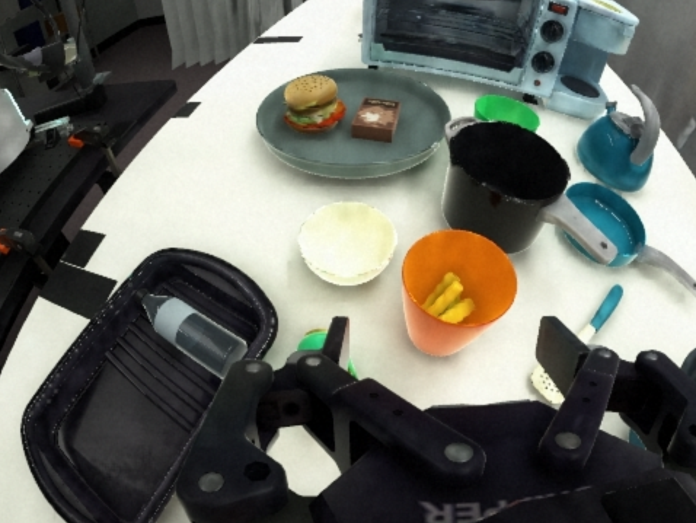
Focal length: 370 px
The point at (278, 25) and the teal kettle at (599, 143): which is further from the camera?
point at (278, 25)
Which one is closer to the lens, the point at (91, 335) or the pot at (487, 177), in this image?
point at (91, 335)
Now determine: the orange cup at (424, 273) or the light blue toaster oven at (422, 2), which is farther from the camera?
light blue toaster oven
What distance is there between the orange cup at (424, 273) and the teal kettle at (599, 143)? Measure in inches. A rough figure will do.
13
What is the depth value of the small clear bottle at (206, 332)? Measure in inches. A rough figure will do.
10
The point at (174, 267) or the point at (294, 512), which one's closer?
point at (294, 512)
